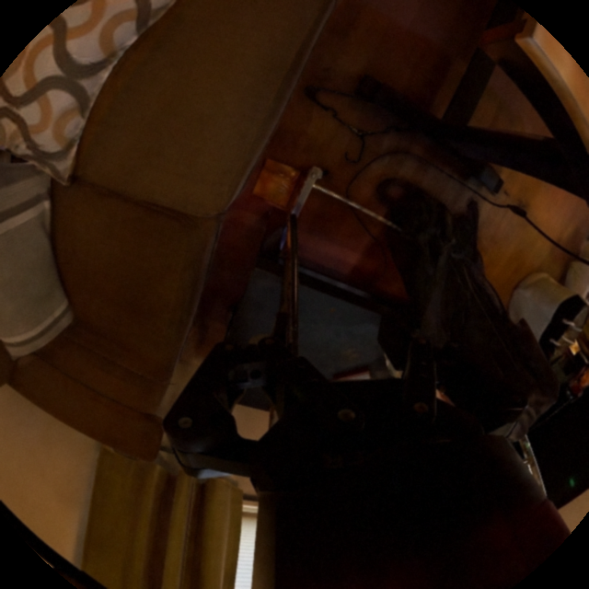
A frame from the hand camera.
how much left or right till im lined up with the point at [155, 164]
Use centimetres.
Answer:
Left: 26.8 cm
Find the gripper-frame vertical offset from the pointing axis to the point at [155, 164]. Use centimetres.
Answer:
Up: 17.3 cm
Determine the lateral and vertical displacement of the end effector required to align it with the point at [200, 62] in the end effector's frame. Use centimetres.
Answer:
Left: 17.7 cm, up: 34.2 cm
